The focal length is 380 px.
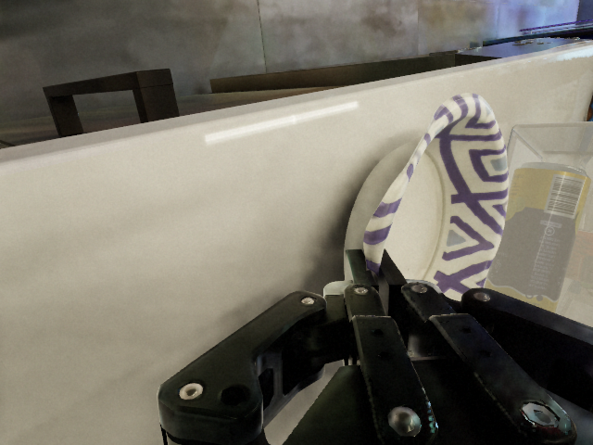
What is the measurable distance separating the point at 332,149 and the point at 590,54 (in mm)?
509

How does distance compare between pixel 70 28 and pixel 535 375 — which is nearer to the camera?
pixel 535 375

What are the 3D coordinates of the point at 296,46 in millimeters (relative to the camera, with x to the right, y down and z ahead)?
(-2, -577, 1249)

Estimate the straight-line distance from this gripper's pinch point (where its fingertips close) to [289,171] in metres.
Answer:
0.055

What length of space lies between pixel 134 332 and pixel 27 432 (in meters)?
0.038

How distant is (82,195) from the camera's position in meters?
0.108

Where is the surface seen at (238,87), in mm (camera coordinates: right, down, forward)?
(-128, -297, 838)

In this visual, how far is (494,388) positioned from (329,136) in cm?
12.4

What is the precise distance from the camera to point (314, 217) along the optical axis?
0.588 ft

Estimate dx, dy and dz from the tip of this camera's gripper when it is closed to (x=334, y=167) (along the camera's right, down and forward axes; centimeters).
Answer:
(-1.2, -4.8, 0.9)

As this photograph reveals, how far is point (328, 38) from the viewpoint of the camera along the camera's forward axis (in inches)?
52.88

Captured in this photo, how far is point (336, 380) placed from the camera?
0.303 feet

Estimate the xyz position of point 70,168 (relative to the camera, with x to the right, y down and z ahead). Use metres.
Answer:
(-0.062, -0.015, 0.105)

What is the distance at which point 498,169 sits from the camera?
22.6cm

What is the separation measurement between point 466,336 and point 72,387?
0.116 m

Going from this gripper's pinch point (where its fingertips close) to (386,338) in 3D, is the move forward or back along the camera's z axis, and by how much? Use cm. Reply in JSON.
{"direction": "back", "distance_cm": 7.9}

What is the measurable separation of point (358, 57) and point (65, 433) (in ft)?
5.113

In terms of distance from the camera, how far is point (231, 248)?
14.9 cm

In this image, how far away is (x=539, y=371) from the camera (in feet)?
0.356

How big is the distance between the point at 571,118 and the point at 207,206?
1.748ft

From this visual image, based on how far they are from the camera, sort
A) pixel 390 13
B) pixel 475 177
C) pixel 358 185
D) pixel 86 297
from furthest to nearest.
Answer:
pixel 390 13, pixel 475 177, pixel 358 185, pixel 86 297

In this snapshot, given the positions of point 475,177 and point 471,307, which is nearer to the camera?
point 471,307

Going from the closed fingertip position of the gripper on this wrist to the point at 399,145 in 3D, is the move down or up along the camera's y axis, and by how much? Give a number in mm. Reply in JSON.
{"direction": "up", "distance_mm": 66}

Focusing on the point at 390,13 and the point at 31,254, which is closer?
the point at 31,254

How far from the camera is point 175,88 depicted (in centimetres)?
99.8

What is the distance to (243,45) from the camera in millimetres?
1112

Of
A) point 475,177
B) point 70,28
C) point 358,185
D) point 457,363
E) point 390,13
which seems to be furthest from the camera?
point 390,13
